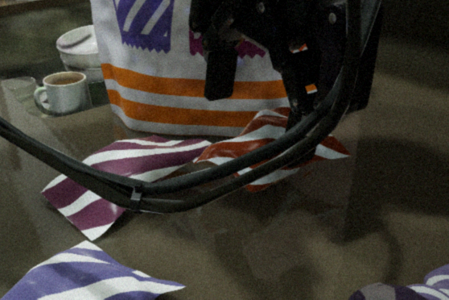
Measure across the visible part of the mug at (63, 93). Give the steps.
Physical span: about 10.8 cm
Opposite edges: (34, 100), (88, 88)
Apparent span = sqrt((88 - 34)^2 + (100 - 88)^2) = 55 px
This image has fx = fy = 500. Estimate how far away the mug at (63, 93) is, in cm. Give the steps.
Distance from the camera = focal length * physical span / apparent span = 500 * 10.8 / 55 = 98.2 cm
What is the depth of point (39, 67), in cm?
121.8
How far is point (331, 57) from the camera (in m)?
0.249
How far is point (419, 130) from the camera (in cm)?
43.4
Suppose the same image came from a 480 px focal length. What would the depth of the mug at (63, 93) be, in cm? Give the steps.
Distance from the camera = focal length * physical span / apparent span = 480 * 10.8 / 55 = 94.3 cm
